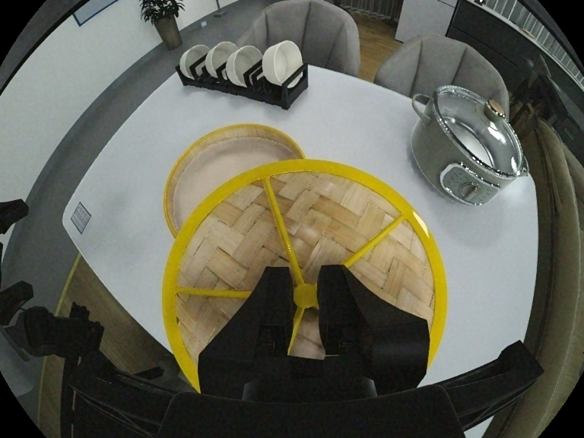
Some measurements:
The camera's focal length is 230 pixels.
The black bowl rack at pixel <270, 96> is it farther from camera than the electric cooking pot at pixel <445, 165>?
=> Yes
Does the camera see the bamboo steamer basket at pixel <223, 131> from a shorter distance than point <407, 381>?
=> No
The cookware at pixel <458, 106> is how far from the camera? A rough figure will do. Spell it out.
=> Twenty-nine centimetres
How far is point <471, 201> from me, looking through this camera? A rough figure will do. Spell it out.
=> Thirty-three centimetres
